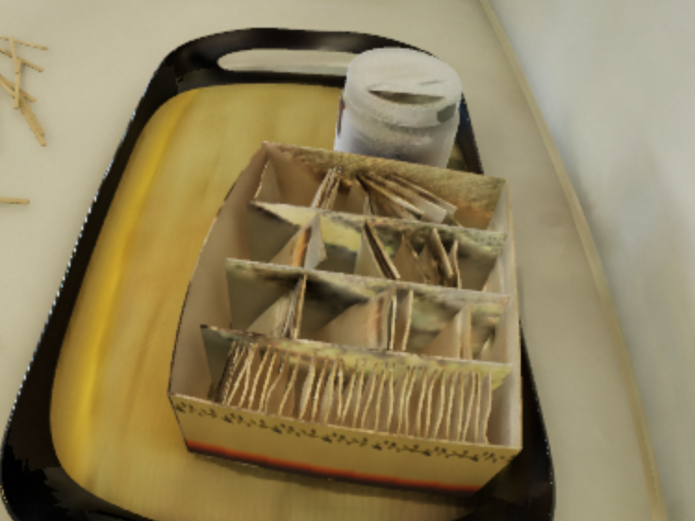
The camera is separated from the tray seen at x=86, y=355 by twenty-nine centimetres.
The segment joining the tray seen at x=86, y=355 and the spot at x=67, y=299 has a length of four centimetres.
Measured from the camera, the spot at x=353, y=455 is twenty-three centimetres away.
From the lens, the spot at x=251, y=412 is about twenty-one centimetres away.
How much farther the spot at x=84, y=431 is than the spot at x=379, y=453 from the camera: four centimetres.
